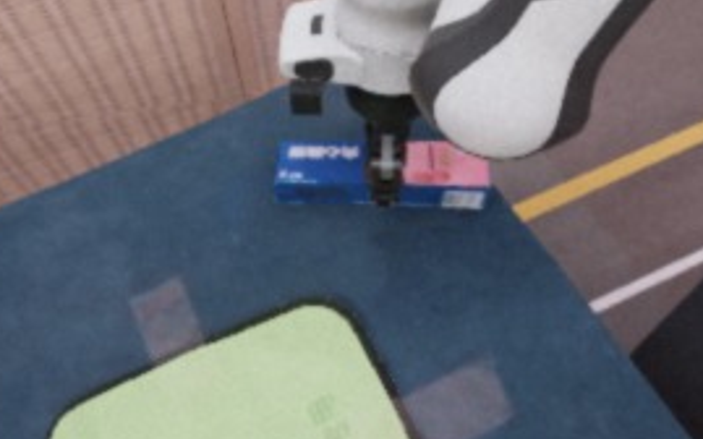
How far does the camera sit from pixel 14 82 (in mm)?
1012

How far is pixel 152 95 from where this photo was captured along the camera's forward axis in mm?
1154

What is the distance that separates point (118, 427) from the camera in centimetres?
59.4

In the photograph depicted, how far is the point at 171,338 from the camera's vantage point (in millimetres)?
634

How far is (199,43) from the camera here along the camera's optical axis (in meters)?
1.090

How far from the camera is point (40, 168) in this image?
121.4 cm

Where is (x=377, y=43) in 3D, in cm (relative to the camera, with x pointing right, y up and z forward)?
(1.6, 12.5, 46.6)

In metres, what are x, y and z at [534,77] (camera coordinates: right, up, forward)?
(0.089, 0.073, 0.342)

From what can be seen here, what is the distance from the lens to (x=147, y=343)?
0.632m

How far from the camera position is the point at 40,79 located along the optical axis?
102.7cm

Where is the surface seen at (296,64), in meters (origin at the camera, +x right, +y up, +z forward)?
(-0.044, 0.119, 0.501)

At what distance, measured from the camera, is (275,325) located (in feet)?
2.088
